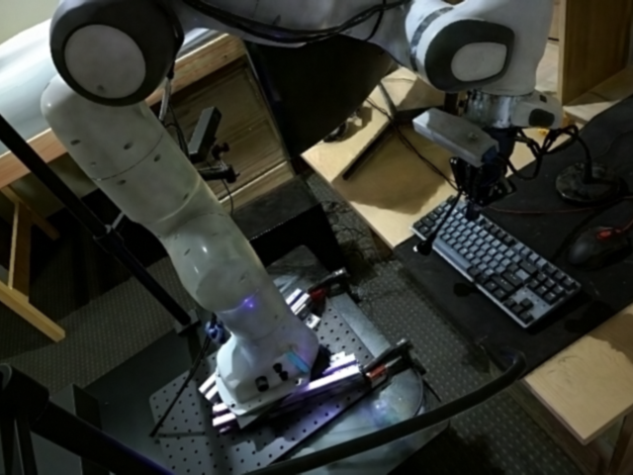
1. Need depth of the spot at column 323, row 118 from the camera. Answer in cm. Format: JSON
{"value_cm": 122}
2. Can you tell me whether the mouse at column 597, row 247 or the spot at column 112, row 100 is closer to the camera? Format: JSON
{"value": "spot at column 112, row 100"}
3. How much farther off is the spot at column 354, row 135 than the spot at column 421, row 205 in cm? Format: JSON
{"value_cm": 31}
4. How far away does the spot at column 166, row 397 sit from the point where this was shot in cm? Format: JSON
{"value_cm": 103}
5. What's the depth to the spot at column 142, row 103 in cm? Format: JSON
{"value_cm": 55}
6. Is the spot at column 205, row 60 less than 110 cm from the camera? Format: JSON
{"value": false}
